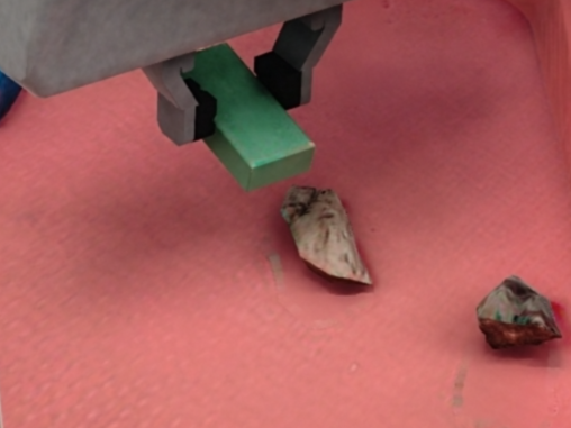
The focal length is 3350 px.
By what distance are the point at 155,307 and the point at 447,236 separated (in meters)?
0.115

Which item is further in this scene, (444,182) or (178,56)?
(444,182)

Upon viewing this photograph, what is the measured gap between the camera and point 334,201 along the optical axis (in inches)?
50.23

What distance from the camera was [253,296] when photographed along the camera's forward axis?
124.9cm

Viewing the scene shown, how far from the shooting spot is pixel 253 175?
1.221 metres

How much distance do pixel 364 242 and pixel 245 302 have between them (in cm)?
5.6

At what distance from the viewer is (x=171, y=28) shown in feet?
3.869

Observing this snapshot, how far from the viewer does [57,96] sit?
4.421 ft

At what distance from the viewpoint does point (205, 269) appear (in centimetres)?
126.2

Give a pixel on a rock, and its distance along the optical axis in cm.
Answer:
(508, 325), 120.3 cm

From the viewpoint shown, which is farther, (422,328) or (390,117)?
(390,117)

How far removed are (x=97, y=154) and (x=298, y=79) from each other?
112mm

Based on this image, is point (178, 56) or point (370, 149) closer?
point (178, 56)

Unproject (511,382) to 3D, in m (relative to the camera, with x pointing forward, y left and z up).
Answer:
(1.207, -0.081, -0.061)

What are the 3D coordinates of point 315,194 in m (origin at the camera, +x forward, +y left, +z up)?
(1.283, -0.011, 0.007)

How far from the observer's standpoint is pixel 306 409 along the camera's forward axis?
1200mm

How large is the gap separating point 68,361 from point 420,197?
0.519 feet

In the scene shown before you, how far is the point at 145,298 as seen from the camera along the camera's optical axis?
1.250 m
